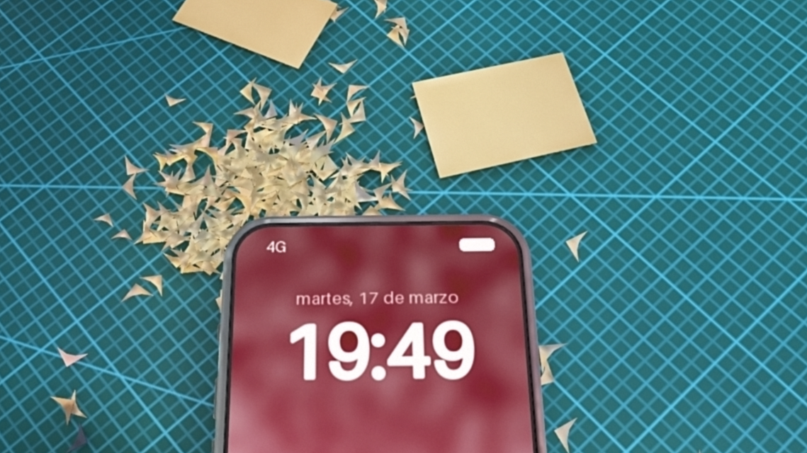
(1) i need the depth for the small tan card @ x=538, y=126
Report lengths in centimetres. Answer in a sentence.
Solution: From the lens, the small tan card @ x=538, y=126 is about 28.3 cm away.
